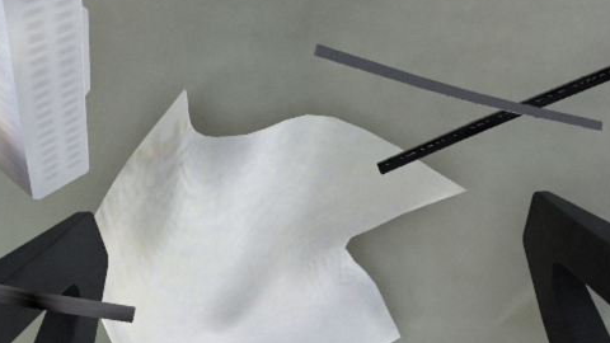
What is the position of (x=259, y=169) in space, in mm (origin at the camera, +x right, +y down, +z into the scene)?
(-10, 0, 126)

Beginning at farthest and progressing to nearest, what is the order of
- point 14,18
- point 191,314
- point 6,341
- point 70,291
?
point 191,314, point 70,291, point 6,341, point 14,18

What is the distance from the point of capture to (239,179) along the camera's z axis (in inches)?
4.87

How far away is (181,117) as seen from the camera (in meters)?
0.13

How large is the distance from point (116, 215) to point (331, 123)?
0.05 m

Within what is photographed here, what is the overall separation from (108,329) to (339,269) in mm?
56

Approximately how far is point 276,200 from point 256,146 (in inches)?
0.54

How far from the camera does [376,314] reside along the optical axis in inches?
5.93

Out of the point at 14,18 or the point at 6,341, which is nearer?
the point at 14,18

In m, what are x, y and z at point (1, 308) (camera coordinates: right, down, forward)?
(-0.044, 0.020, 0.083)

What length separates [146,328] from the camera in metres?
0.13

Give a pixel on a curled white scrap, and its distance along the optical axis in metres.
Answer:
[270,258], 0.130 metres

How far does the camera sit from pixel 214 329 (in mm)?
132

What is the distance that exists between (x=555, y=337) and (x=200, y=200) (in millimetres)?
77

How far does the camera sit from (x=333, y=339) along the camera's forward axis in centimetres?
14.7

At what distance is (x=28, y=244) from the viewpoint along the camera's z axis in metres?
0.10

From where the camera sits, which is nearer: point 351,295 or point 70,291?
point 70,291

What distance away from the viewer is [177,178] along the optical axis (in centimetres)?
12.2
